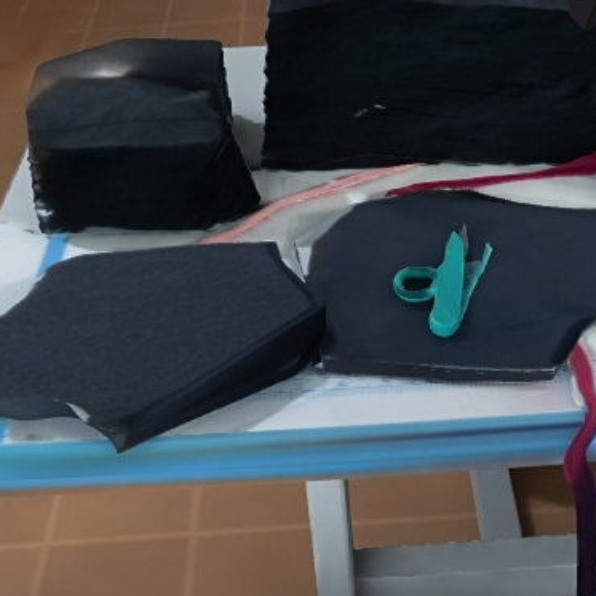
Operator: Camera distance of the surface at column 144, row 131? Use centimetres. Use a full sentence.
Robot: The camera depth at the surface at column 144, row 131 is 85.5cm.
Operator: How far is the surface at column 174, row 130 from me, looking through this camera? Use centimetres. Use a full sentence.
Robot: The camera is separated from the surface at column 174, row 130 by 85.3cm.
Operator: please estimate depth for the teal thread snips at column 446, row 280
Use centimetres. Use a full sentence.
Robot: The teal thread snips at column 446, row 280 sit 74.8cm from the camera.
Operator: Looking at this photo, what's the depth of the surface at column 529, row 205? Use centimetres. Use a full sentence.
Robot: Along the camera's viewing axis, the surface at column 529, row 205 is 82.9cm out.
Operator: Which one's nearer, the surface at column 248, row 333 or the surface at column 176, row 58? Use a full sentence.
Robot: Between the surface at column 248, row 333 and the surface at column 176, row 58, the one closer to the camera is the surface at column 248, row 333.
